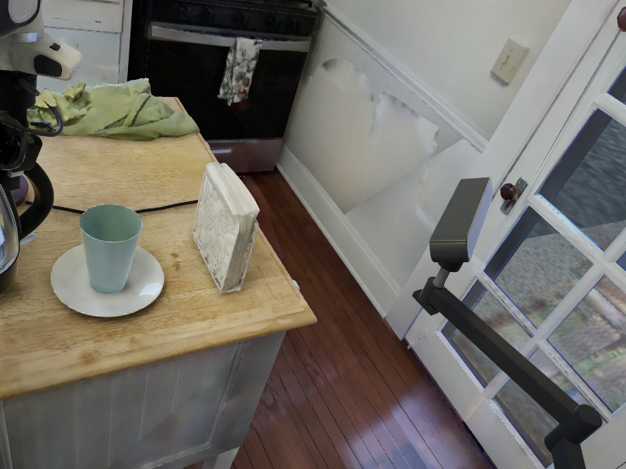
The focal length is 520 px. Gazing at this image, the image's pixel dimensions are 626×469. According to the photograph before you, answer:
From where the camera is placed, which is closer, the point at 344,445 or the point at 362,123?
the point at 344,445

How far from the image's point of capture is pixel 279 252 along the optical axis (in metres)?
2.444

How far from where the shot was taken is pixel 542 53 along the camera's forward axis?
1.549m

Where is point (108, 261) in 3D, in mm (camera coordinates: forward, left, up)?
(777, 305, -41)

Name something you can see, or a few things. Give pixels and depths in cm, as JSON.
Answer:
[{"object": "light green cup", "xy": [106, 261], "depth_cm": 77.6}, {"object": "white napkin holder", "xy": [228, 240], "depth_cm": 85.4}, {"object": "white plate", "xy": [130, 298], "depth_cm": 84.3}]

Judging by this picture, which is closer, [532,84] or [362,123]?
[532,84]

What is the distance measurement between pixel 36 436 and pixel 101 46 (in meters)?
1.675

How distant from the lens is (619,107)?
4.571ft

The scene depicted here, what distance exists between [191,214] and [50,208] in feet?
0.954

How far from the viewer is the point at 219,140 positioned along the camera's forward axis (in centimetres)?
256.8

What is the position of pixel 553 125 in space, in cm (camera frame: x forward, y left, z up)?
(155.6, -71.8, 32.6)

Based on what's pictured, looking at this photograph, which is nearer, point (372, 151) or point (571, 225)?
point (571, 225)

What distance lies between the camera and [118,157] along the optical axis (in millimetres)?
1124

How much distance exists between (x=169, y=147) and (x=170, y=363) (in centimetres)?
53.4

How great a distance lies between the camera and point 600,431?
1524 millimetres

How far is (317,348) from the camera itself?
6.789 feet

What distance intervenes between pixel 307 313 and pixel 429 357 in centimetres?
130.4

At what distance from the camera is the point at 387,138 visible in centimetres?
218.4
